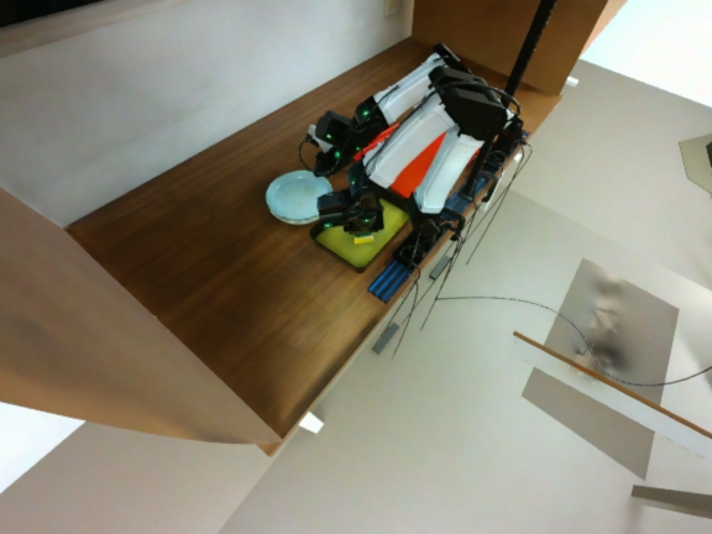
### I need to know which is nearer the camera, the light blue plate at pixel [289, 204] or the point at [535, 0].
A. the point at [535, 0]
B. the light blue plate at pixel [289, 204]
B

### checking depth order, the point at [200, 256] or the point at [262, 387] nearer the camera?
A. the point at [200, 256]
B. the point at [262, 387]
B

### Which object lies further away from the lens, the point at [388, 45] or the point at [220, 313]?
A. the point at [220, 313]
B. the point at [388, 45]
B

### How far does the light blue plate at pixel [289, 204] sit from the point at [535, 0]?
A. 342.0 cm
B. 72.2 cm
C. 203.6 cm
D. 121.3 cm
D

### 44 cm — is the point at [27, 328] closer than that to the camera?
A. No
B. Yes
B

